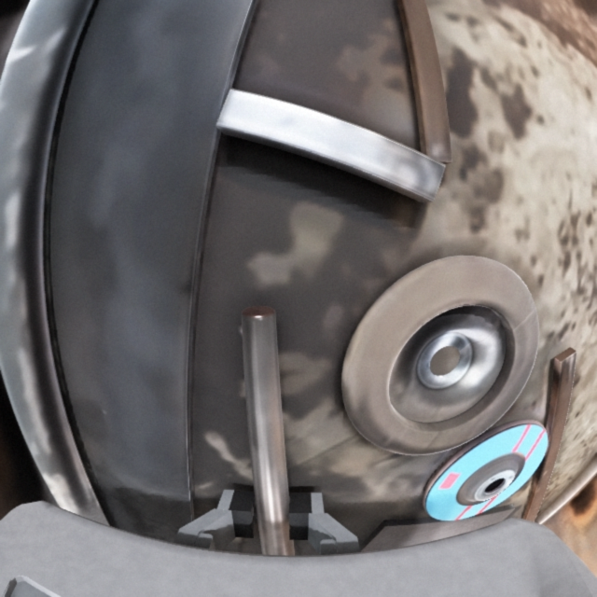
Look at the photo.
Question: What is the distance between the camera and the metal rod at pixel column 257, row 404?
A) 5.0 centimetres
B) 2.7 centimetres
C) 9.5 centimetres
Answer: C

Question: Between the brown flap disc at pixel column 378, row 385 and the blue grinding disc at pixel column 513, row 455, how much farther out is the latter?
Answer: 2.2 centimetres

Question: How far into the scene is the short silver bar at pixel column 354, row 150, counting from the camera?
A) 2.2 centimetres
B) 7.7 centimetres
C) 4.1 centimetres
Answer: B

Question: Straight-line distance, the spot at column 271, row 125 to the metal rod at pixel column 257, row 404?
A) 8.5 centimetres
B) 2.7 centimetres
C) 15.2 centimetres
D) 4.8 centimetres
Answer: A

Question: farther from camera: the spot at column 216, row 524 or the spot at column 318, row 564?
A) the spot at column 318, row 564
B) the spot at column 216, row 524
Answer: B

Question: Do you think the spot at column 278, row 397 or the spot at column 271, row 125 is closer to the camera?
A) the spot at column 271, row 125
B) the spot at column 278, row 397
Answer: A

